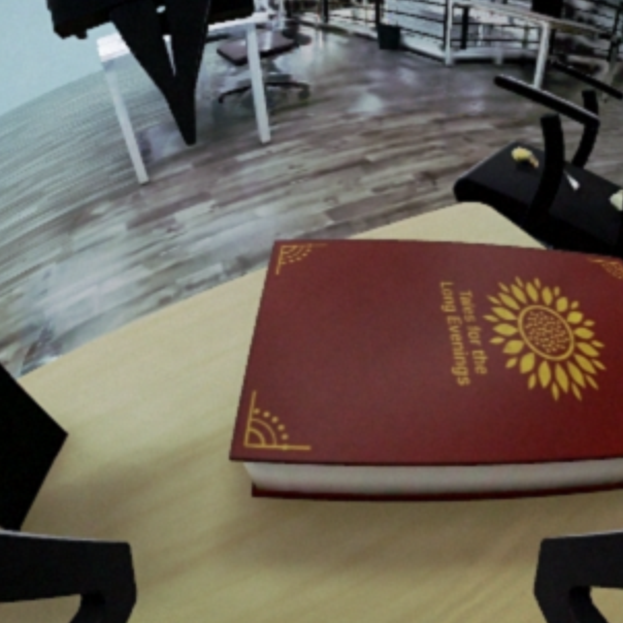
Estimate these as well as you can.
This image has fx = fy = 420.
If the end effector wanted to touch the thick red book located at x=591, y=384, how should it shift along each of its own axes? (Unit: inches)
Right by 5.9 inches, up by 1.5 inches, forward by 4.9 inches

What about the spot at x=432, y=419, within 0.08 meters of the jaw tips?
No

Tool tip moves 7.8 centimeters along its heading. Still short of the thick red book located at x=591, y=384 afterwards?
Yes

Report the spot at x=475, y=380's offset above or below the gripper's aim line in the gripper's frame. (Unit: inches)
Up by 1.6 inches

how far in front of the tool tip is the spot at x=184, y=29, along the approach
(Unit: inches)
~2.0 inches

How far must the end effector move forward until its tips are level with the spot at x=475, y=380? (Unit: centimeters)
~13.2 centimeters

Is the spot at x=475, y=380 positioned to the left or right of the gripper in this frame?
Right

